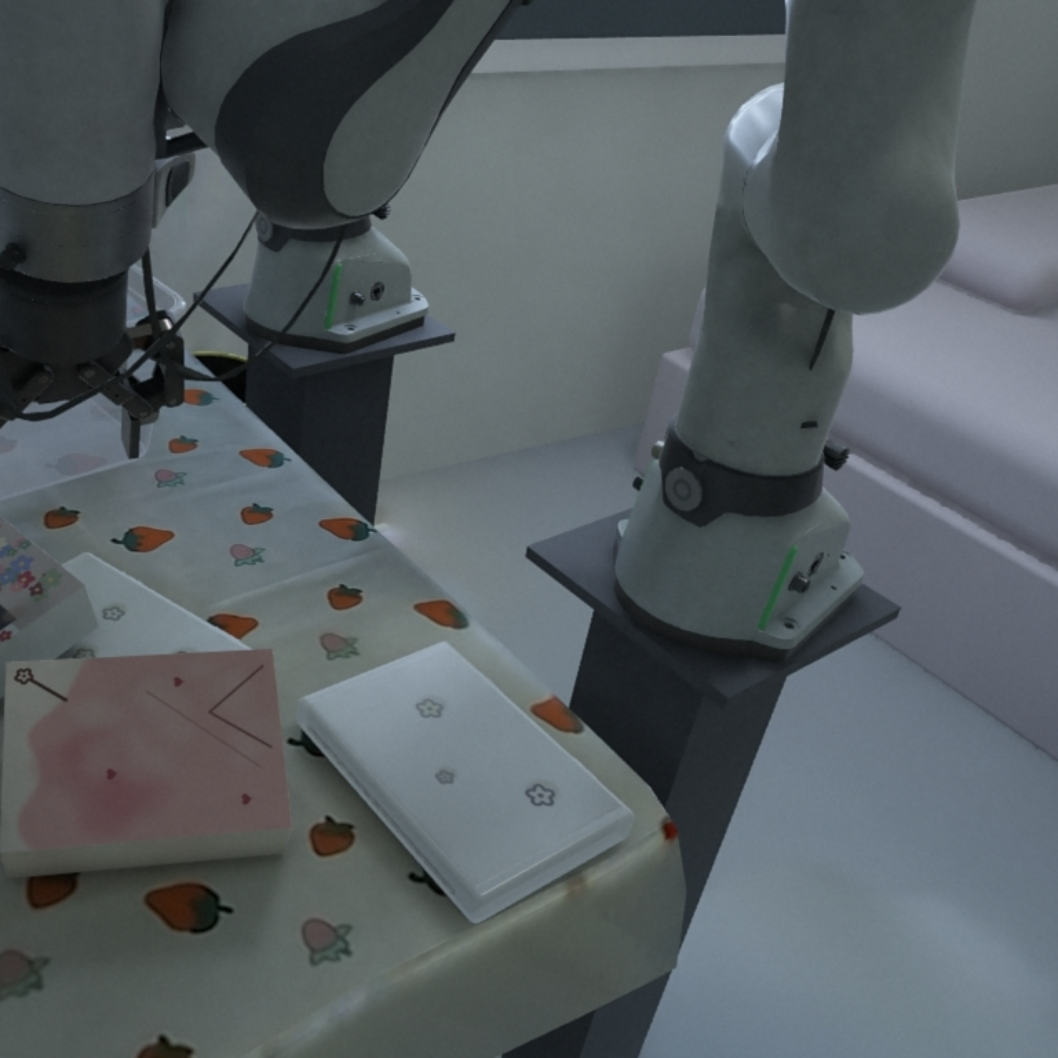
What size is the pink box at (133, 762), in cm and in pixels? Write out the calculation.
Real size ≈ 16.5 cm
Edge pixels: (2, 770), (284, 755)
Size in the image = sqrt((284 - 2)^2 + (770 - 755)^2) = 282 px
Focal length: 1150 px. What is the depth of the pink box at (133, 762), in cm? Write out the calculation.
Distance from the camera = focal length * real size / size in the image = 1150 * 16.5 / 282 = 67.3 cm
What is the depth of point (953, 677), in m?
2.030
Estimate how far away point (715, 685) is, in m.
0.875
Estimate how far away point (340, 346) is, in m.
1.292
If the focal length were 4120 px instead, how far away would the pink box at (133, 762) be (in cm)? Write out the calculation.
Distance from the camera = focal length * real size / size in the image = 4120 * 16.5 / 282 = 241.1 cm
